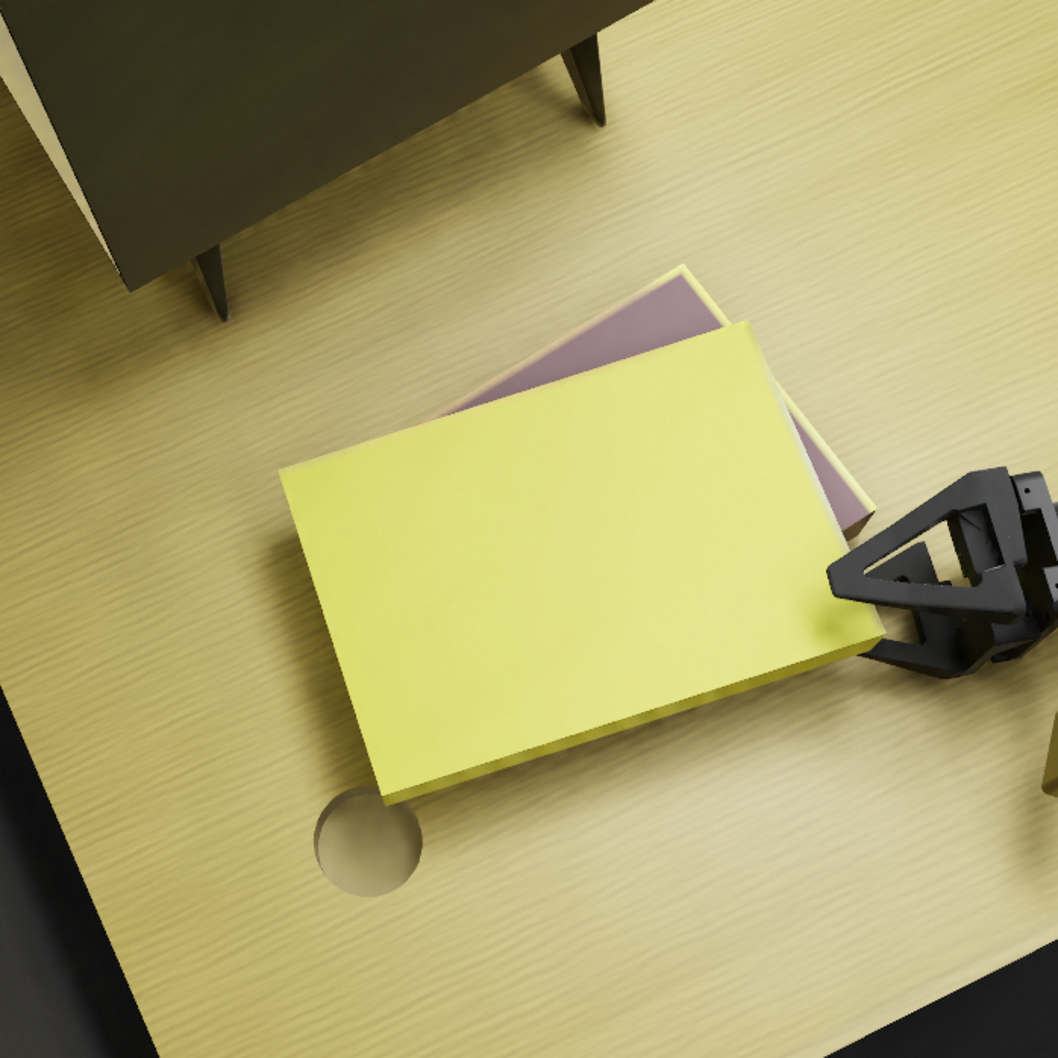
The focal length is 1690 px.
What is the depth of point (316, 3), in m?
0.717
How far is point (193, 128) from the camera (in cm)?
74.7
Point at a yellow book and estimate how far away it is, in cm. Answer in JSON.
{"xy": [493, 617], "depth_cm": 80.9}
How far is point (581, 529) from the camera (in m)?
0.819
